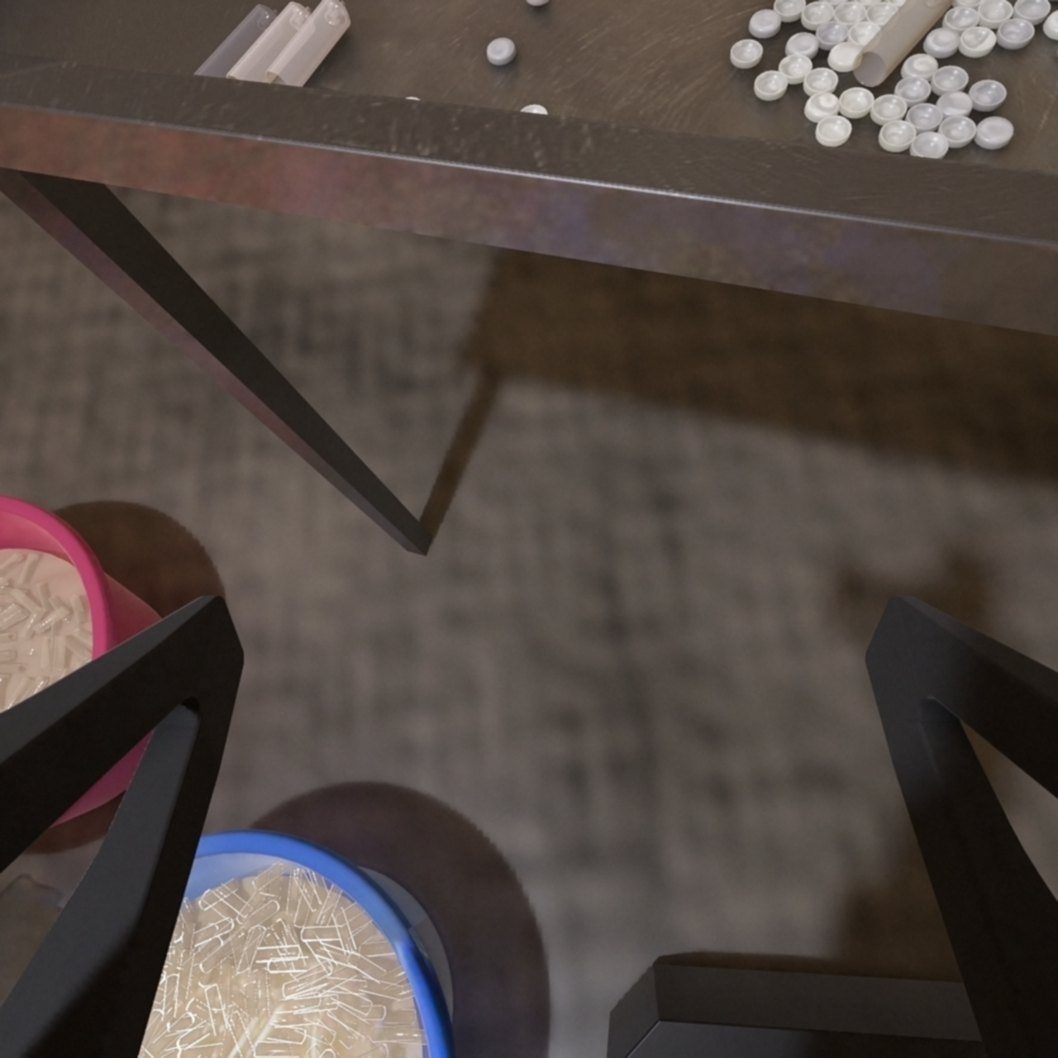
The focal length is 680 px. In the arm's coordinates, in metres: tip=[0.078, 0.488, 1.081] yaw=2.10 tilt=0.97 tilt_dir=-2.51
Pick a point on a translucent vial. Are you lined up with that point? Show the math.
Translucent vial: at (897, 40)
Spot straight below the gripper: (623, 737)
Gap right in the image ≈ 0.122 m
Gap up in the image ≈ 0.241 m
Image right, in the arm's axes = (cos(yaw), sin(yaw)) = (cos(2.10), sin(2.10)) = (-0.505, 0.863)
Image up, in the arm's axes = (-sin(yaw), cos(yaw)) = (-0.863, -0.505)
Move = gap right × image right + gap up × image up = 0.122 × (-0.505, 0.863) + 0.241 × (-0.863, -0.505) = (-0.270, -0.016) m
Goal = tip + move = (0.078, 0.488) + (-0.270, -0.016) = (-0.192, 0.472) m
Distance to move = √((-0.270)² + (-0.016)²) = 0.270 m
Lined up (within 0.02 m)? 0.270 ≥ 0.02, so no
